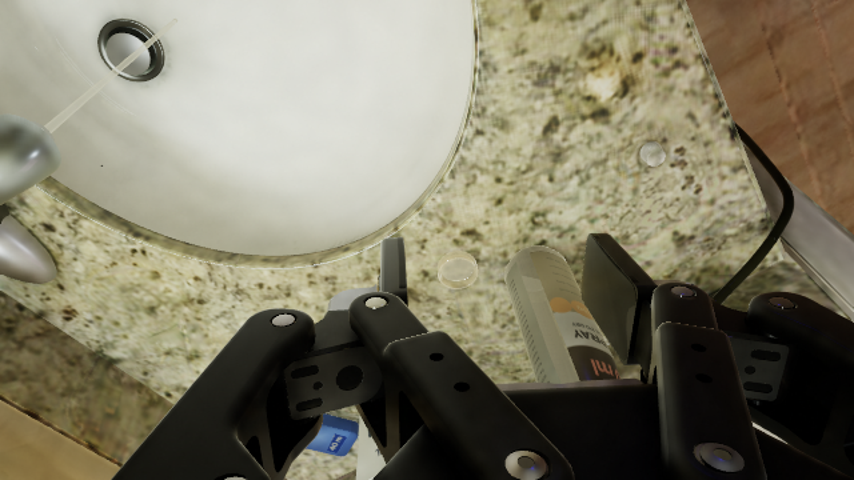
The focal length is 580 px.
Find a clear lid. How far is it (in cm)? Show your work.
Pixel: (450, 272)
Opposite edges: (437, 270), (477, 270)
Apparent span = 477 - 437 = 40 px
True span ~ 3.5 cm
Depth = focal length * true span / apparent span = 580 * 3.5 / 40 = 50.8 cm
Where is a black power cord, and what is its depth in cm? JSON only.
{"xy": [782, 183], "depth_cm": 49.2}
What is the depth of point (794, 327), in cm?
11.5
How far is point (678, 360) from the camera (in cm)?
9.6
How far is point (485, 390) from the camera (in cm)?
8.9
